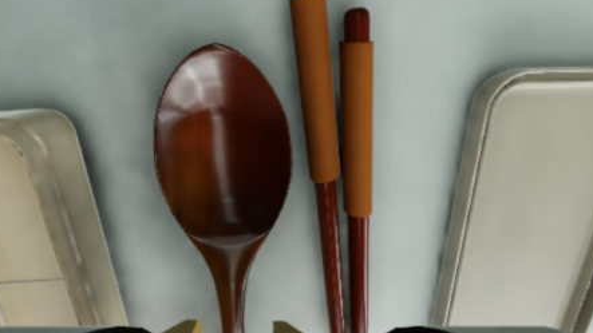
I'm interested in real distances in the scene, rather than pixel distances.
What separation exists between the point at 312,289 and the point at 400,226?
0.134ft

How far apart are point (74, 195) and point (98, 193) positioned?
16 millimetres

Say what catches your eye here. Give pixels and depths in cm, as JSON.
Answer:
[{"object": "brown wooden spoon", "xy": [218, 111], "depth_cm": 8.9}, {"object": "cutlery case lid", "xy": [516, 224], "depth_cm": 11.6}, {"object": "brown wooden chopstick", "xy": [315, 94], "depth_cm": 8.6}]

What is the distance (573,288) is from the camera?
12.8cm

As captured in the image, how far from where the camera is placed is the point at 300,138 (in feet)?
0.326

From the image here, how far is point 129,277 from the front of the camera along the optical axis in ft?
0.371

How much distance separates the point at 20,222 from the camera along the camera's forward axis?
0.098 metres

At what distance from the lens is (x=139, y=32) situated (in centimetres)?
8.3

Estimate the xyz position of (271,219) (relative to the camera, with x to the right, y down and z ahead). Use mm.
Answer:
(-9, 17, 99)

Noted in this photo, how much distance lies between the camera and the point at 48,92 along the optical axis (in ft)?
0.282

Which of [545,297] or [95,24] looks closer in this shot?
[95,24]

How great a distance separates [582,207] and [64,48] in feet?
0.567

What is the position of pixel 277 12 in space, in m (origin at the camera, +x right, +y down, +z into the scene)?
(-0.006, -0.044, 0.085)

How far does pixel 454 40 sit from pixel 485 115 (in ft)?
0.077

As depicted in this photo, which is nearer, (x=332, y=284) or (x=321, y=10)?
(x=321, y=10)

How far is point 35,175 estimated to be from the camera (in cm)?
7.1

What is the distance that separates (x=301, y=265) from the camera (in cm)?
11.8
